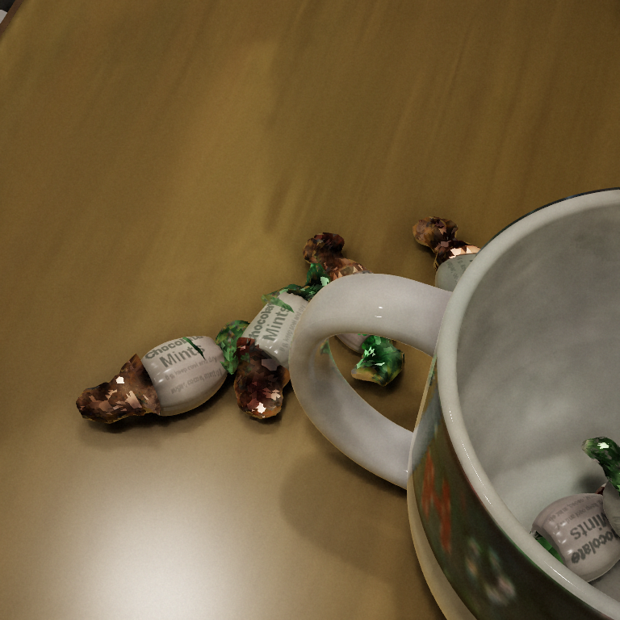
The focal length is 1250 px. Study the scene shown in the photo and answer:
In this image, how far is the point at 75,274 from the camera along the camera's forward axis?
38.3 cm

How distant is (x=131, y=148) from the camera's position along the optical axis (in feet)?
1.356

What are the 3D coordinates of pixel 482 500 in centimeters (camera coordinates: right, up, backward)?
(3.5, -3.9, -25.4)

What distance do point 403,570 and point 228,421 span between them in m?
0.066

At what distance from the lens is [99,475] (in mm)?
346

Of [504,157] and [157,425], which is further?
[504,157]

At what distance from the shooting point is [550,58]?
1.504ft

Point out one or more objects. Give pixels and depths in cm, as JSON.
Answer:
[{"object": "wrapped mint", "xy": [187, 367], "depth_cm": 34.9}]

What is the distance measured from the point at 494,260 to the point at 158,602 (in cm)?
12.7

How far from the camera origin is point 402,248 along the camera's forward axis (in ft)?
1.319

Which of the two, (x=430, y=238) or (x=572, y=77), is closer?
(x=430, y=238)

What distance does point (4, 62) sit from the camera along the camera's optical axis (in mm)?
429

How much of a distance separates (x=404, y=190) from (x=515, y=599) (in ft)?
0.602

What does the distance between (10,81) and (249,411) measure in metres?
0.153

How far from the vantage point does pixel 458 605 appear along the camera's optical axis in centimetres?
29.0

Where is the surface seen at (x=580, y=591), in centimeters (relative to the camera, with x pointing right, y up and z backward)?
(5.3, -5.5, -24.4)

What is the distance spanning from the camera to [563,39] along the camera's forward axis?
1.525ft

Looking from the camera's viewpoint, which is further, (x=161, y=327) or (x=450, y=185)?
(x=450, y=185)
